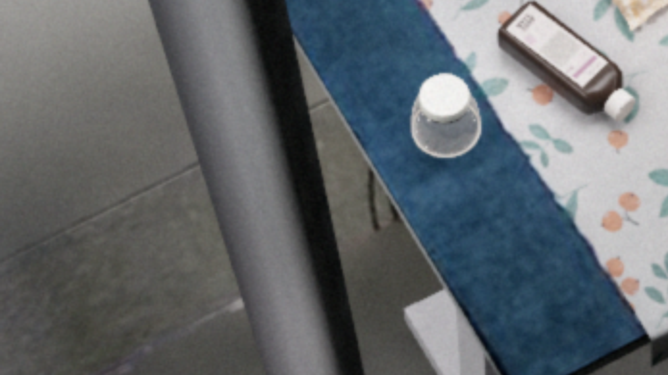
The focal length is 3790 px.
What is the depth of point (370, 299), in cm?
480.3
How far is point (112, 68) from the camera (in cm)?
498.6
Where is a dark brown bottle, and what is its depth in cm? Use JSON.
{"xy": [588, 93], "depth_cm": 408.1}
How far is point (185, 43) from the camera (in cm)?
321.3
